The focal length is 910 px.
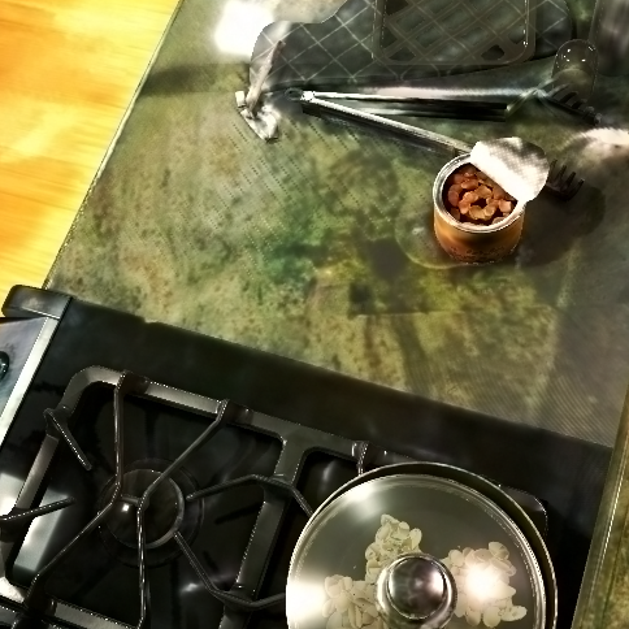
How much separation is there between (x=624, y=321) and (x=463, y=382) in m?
0.159

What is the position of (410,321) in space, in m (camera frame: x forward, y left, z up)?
(0.872, -0.091, -0.007)

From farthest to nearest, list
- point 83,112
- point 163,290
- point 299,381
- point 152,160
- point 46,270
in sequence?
point 83,112
point 46,270
point 152,160
point 163,290
point 299,381

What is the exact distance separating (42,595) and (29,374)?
227 millimetres

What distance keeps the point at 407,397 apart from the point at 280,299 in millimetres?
161

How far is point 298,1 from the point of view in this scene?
1.049m

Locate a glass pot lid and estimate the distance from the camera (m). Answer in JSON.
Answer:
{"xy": [404, 560], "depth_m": 0.640}

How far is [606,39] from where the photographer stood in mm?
903

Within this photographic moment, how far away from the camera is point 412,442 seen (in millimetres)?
822

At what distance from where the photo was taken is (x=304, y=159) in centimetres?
96.2

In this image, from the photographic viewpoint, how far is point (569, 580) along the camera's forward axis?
2.480 feet

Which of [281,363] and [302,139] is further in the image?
[302,139]

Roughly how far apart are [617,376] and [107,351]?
1.590 feet

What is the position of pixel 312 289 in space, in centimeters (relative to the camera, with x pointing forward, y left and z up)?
(89.9, 0.2, 2.5)

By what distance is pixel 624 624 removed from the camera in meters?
0.581

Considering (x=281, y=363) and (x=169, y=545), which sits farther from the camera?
(x=281, y=363)

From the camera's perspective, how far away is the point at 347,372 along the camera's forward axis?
85.9cm

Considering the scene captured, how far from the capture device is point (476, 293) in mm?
875
